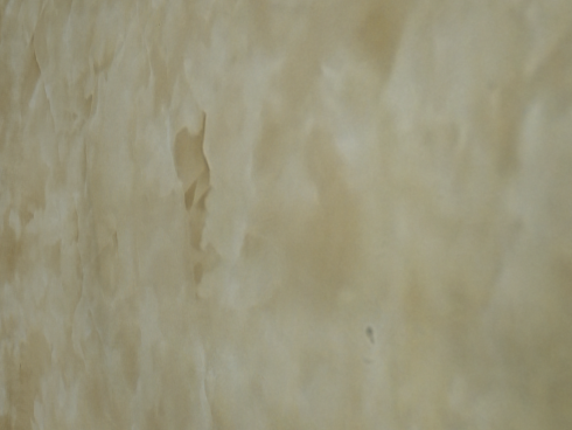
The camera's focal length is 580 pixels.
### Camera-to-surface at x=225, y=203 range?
267 millimeters.

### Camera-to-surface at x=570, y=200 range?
160 millimeters.

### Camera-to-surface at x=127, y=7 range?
335 millimeters.

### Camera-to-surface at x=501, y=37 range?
178 millimeters.

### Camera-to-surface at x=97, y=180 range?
350 millimeters.

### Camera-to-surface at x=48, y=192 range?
394 millimeters.

